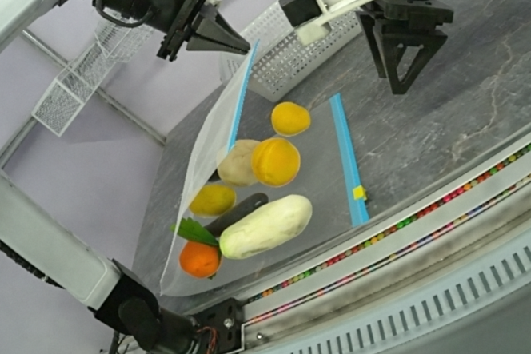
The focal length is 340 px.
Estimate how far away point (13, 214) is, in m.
0.265
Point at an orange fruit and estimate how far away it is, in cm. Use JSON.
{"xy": [200, 262], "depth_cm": 42.0}
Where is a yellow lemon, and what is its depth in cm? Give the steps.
Pixel: (288, 120)
Edge pixels: (272, 119), (310, 119)
Apparent size = 310 - 272 = 38 px
Actual size ≈ 5.7 cm
Depth = focal length × actual size / apparent size = 340 × 5.7 / 38 = 51.0 cm
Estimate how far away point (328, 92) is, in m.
0.541
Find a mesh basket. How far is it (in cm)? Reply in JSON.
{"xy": [65, 87], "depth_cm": 64.6}
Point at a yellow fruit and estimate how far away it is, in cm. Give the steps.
Pixel: (280, 157)
Edge pixels: (251, 162), (299, 162)
Apparent size = 299 - 251 = 48 px
Actual size ≈ 6.2 cm
Depth = focal length × actual size / apparent size = 340 × 6.2 / 48 = 43.9 cm
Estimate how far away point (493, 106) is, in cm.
30.5
